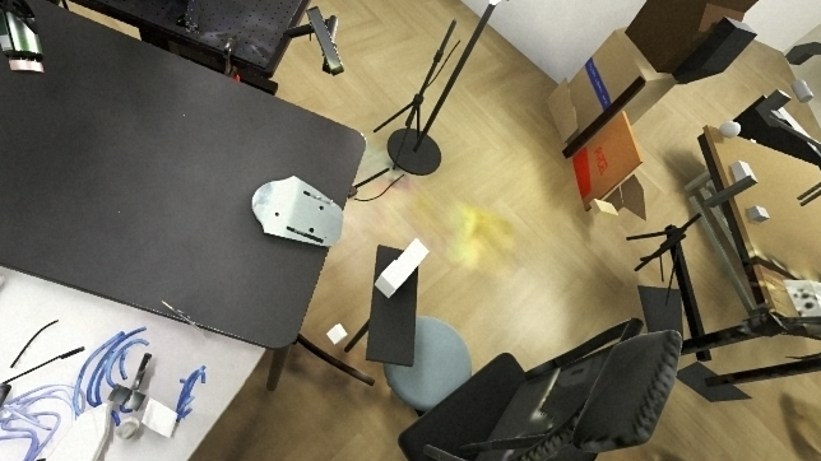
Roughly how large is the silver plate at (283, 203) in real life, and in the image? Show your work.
Actual size ≈ 22.3 cm
Opposite edges: (252, 200), (342, 220)
Size in pixels = √((342 - 252)² + (220 - 200)²) = 92 px
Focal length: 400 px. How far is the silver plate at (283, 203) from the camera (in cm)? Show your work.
Depth = focal length × actual size / size in pixels = 400 × 22.3 / 92 = 97.0 cm
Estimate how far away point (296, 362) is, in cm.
158.1
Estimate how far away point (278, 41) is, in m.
1.25
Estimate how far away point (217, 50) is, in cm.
116.5
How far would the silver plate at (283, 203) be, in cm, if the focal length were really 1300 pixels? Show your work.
Depth = focal length × actual size / size in pixels = 1300 × 22.3 / 92 = 315.1 cm
